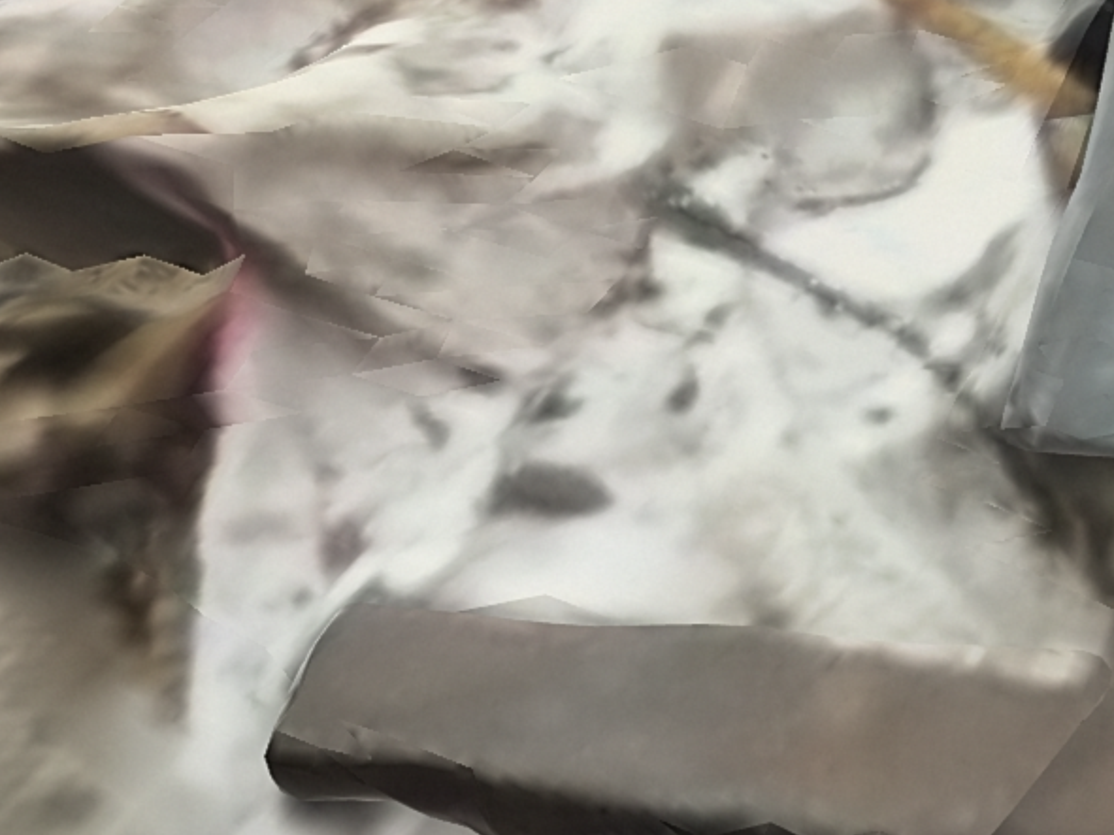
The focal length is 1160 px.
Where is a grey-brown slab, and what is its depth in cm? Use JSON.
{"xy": [688, 777], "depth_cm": 15.5}
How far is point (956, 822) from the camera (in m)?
0.15
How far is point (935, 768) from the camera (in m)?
0.16
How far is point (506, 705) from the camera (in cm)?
16.2
